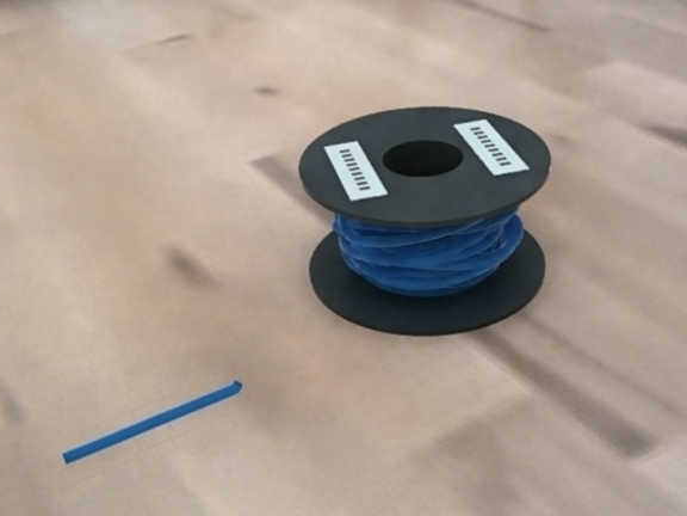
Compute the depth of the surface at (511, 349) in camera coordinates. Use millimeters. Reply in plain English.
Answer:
I'd say 261 mm.
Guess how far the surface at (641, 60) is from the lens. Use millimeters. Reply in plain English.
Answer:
Roughly 420 mm from the viewpoint.
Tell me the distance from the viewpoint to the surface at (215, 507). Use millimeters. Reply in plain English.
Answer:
Looks like 220 mm.
